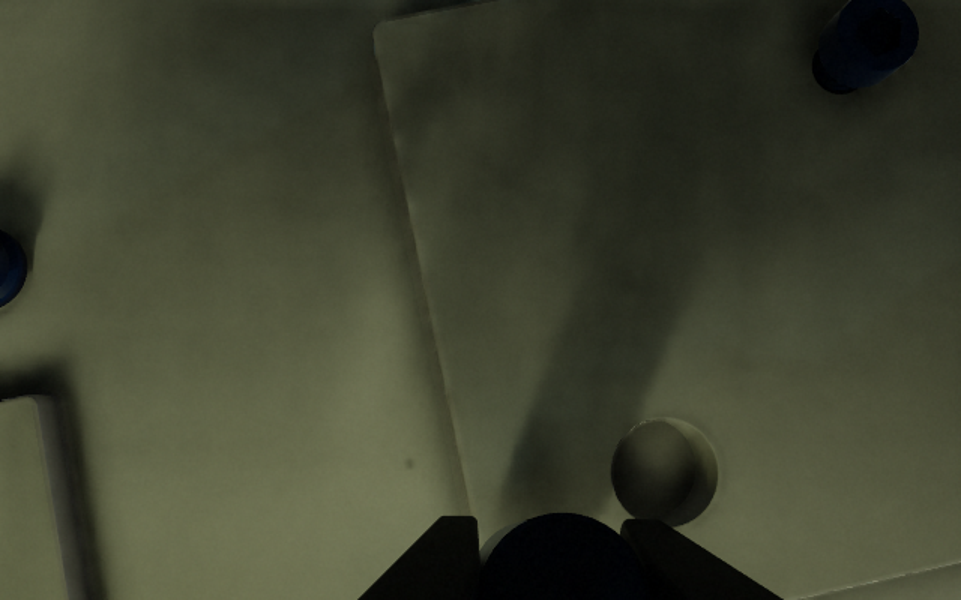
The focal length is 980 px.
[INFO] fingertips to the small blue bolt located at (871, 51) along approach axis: 5.8 centimeters.
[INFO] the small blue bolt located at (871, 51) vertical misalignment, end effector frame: 5.4 centimeters up.
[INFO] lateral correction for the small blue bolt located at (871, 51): Right.
